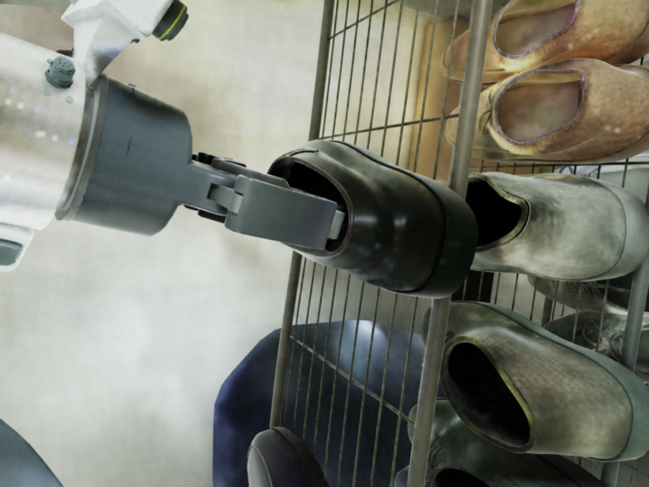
[request] Which one is more in the foreground, the dark shoe at (408, 252) or the spot at (430, 179)?
[reply] the dark shoe at (408, 252)
[request] Depth of the shoe rack at (466, 134) from the viewer?
[reply] roughly 37.9 cm
[request] how about the spot at (389, 407), is it farther than 20 cm from the camera
[reply] yes
[request] Depth to the spot at (216, 215), please.
[reply] roughly 31.5 cm
[request] From the camera, how far is the spot at (410, 305)?
[reply] roughly 101.8 cm
[request] How far is it from the spot at (44, 88) over to the dark shoe at (408, 252)?
[reply] roughly 20.1 cm
[request] The spot at (535, 58) and the spot at (44, 88): which one is nearer to the camera?
[reply] the spot at (44, 88)
